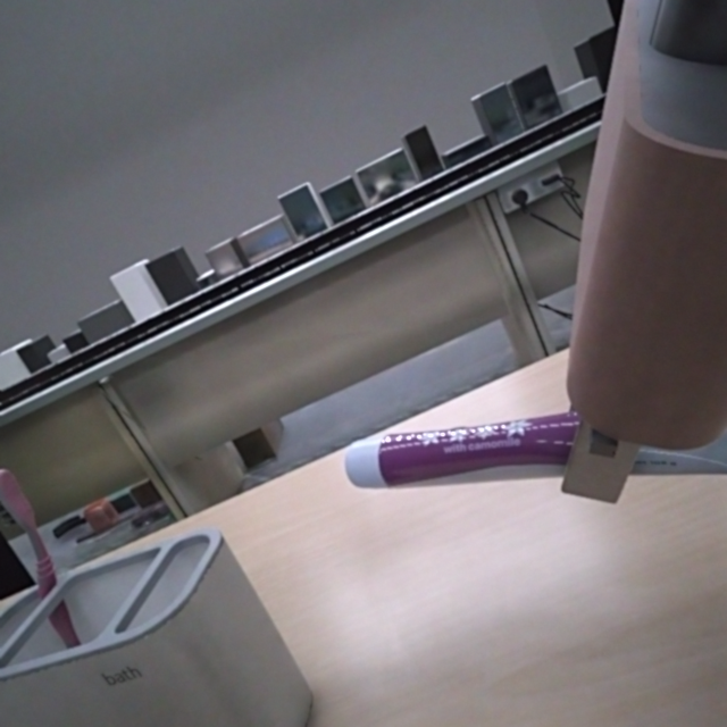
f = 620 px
Input: What's the depth of the toothbrush at 14,509 in this frame? Reply in plain English.
Output: About 340 millimetres from the camera.
Input: Determine whether the point at 256,677 or the point at 230,248 is closer to the camera. Reply in plain English.
Output: The point at 256,677 is closer to the camera.
Input: Give the depth of the dark teal rectangular block at 304,214 relative to the camera. Reply in plain English.
Output: Somewhere near 1713 millimetres.
Input: For this image, determine the depth of the point at 0,652. Reply in plain English.
Output: 307 millimetres or so.
Input: Tell me the distance between the camera and the point at 687,364. Reply in plain English.
Output: Maybe 146 millimetres.
Input: The point at 500,426 closer than 600 millimetres to the lens? True or false?
Output: true
Input: At what distance from the camera does the point at 310,219 appear? Reply in plain English.
Output: It's about 1718 millimetres away.
Input: What distance is the point at 377,674 from the camera at? Reply in plain English.
Output: I'd say 339 millimetres.
